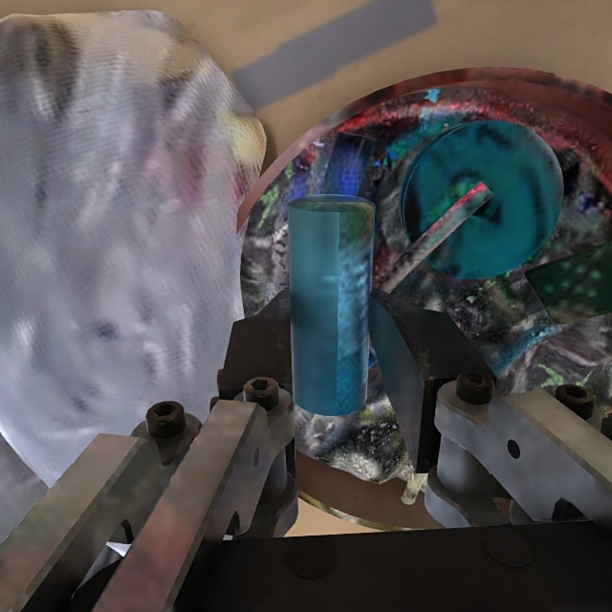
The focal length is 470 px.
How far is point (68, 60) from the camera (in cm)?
12.2
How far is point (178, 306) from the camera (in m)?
0.114
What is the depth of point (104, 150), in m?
0.112
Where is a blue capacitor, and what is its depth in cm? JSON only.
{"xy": [344, 253], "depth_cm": 11.6}
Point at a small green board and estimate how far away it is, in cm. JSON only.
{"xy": [568, 287], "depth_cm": 13.9}
